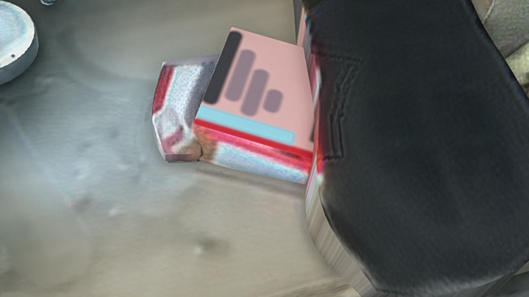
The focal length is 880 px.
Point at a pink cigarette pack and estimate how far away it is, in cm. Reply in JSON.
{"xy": [236, 114], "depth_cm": 26.0}
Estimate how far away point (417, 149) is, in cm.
24.0
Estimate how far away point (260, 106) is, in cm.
26.4
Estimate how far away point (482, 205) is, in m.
0.23
